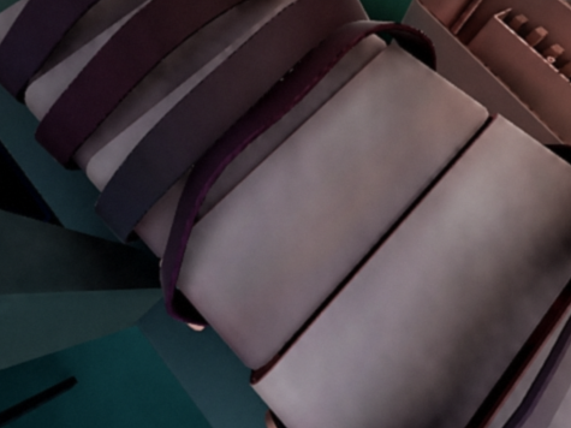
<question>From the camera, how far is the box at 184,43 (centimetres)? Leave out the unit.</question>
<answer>12.3</answer>
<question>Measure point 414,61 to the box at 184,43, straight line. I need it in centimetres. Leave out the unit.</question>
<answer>12.1</answer>
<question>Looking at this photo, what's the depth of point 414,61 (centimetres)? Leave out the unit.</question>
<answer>12.5</answer>
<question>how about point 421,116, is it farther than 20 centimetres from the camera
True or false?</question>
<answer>False</answer>
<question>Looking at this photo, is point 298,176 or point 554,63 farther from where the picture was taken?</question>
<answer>point 554,63</answer>
